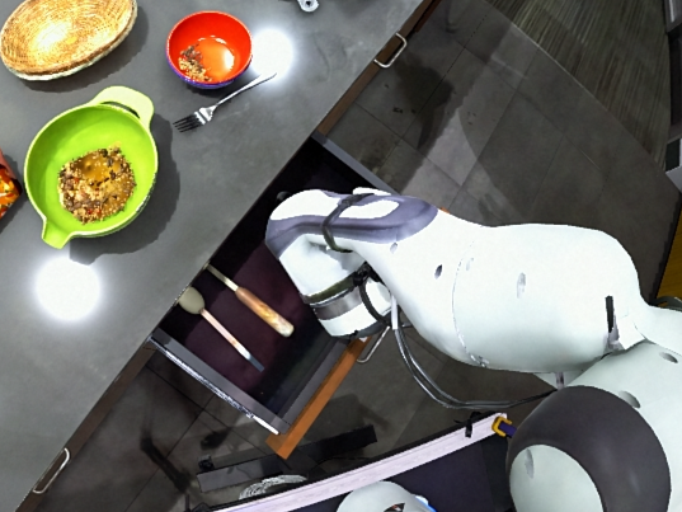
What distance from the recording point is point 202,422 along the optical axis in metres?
1.539

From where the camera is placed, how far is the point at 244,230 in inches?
34.98

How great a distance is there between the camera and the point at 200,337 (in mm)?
832

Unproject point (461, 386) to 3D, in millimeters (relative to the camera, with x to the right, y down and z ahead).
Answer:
(443, 472, 1820)

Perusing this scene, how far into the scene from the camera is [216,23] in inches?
30.93

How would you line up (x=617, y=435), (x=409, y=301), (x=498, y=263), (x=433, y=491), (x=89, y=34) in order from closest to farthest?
(x=617, y=435) → (x=498, y=263) → (x=409, y=301) → (x=89, y=34) → (x=433, y=491)

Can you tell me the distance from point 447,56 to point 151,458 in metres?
1.927

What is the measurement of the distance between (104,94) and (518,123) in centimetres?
188.5

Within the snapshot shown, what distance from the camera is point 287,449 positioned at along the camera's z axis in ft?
2.515

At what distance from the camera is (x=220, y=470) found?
1434 millimetres

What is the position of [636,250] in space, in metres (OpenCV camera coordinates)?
(1.419, -0.013, 2.222)

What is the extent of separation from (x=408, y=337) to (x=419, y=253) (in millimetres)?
1431

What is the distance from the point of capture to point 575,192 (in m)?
2.162

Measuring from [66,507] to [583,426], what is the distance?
165.0 cm

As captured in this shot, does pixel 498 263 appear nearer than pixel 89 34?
Yes

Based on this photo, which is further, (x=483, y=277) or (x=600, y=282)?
(x=483, y=277)

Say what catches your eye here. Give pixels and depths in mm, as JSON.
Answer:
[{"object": "wicker basket", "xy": [31, 46], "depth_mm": 701}, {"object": "green bowl", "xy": [65, 130], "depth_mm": 660}]

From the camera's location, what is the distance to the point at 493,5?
226.0cm
